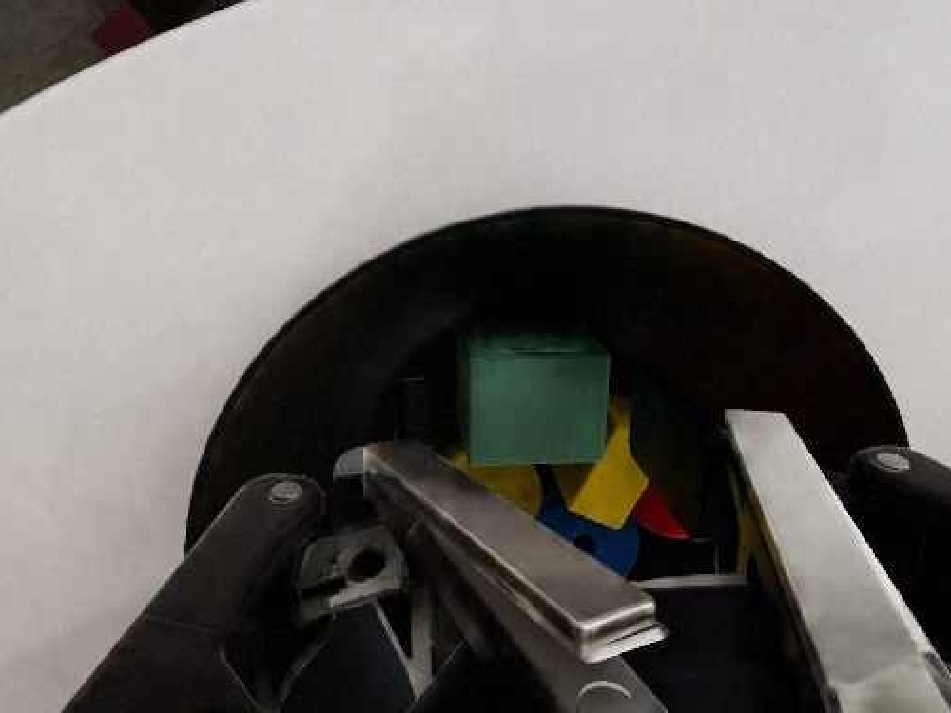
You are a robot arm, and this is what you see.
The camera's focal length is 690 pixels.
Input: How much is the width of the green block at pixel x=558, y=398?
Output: 43 mm
